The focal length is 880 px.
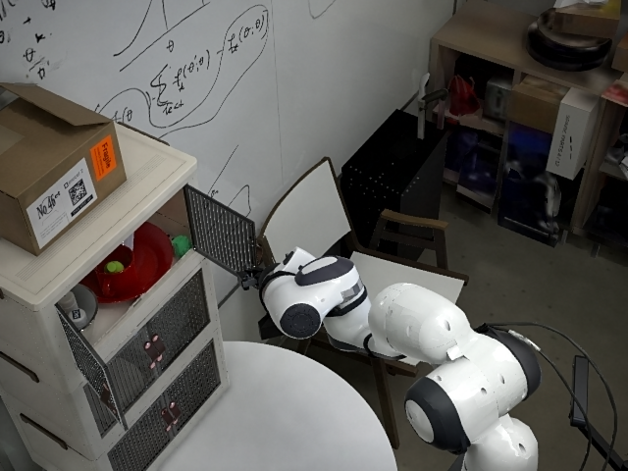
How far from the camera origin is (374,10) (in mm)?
2973

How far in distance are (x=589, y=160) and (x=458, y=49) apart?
2.185ft

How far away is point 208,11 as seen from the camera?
2.18 metres

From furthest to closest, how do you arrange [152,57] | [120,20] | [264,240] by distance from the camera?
[264,240] > [152,57] > [120,20]

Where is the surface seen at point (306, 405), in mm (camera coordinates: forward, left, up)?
(2377, 20, -461)

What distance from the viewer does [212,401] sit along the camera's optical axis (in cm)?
236.8

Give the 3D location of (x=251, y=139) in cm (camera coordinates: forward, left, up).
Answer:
(261.1, 18.5, 28.4)

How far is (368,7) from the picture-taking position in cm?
292.7

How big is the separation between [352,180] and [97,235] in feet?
5.50

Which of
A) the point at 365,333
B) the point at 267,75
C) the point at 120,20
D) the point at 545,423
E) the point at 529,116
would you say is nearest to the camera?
the point at 365,333

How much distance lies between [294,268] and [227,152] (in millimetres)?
927

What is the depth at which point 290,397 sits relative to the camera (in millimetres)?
2395

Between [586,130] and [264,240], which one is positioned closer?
[264,240]

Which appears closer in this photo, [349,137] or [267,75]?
[267,75]

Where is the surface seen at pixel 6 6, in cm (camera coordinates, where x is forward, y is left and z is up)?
(164.5, 57.6, 42.9)

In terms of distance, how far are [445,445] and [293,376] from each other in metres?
1.21

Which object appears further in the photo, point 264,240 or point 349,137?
point 349,137

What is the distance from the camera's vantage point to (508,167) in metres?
3.62

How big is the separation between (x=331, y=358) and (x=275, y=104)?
115.7 centimetres

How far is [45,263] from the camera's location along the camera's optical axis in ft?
5.38

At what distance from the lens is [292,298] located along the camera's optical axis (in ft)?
5.09

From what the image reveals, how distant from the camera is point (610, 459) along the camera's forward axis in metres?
1.86

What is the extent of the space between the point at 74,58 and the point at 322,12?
40.46 inches
